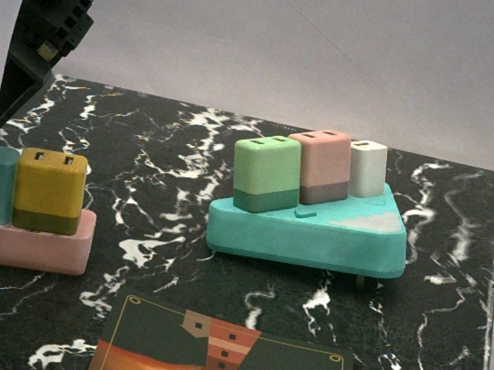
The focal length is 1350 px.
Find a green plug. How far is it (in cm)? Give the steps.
Pixel: (278, 186)
Edge pixels: (265, 212), (268, 137)
Size in the image = √((268 - 265)² + (212 - 137)²) = 75 px
Actual size ≈ 5.2 cm
Depth = focal length × actual size / size in the image = 1350 × 5.2 / 75 = 93.6 cm
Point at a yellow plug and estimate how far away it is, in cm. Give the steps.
Pixel: (53, 172)
Edge pixels: (43, 232), (54, 151)
Size in the image = √((54 - 43)² + (232 - 151)²) = 82 px
Actual size ≈ 5.0 cm
Depth = focal length × actual size / size in the image = 1350 × 5.0 / 82 = 82.3 cm
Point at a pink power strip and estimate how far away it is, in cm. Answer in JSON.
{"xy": [21, 242], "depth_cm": 83.8}
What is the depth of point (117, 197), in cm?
96.8
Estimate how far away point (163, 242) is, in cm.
91.5
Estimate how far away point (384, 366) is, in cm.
81.3
